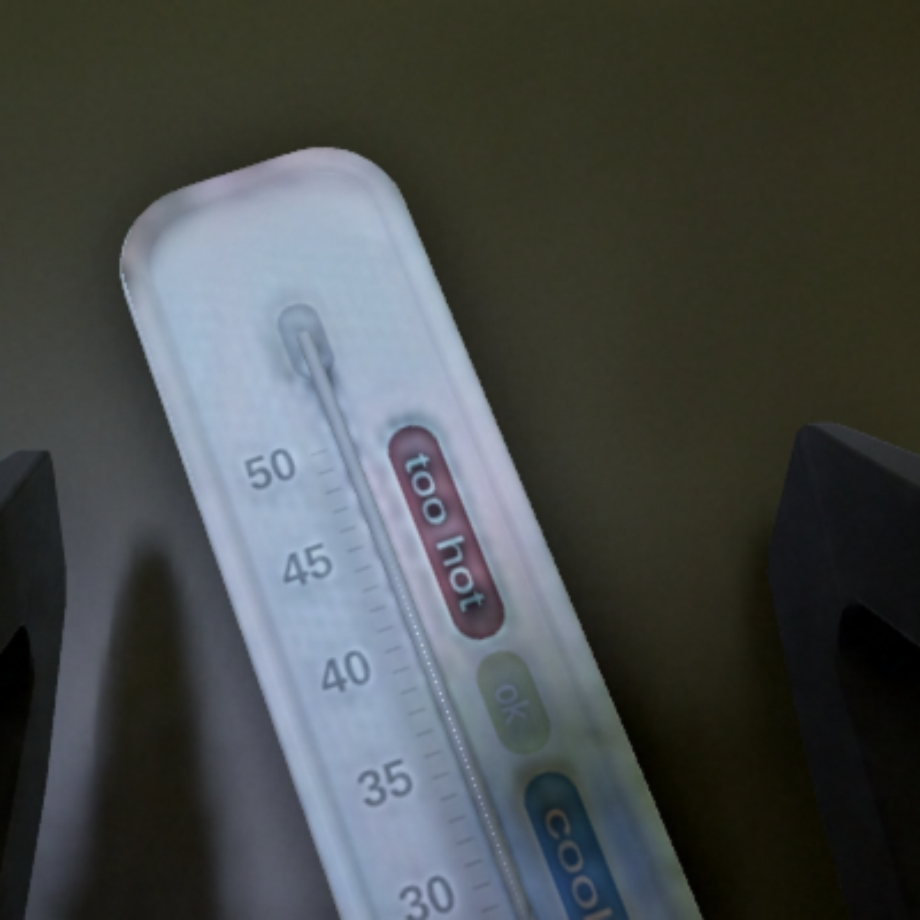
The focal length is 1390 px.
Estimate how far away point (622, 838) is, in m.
0.122
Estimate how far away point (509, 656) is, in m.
0.127
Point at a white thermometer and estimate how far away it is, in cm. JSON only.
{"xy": [247, 302], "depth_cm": 13.7}
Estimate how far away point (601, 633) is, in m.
0.137
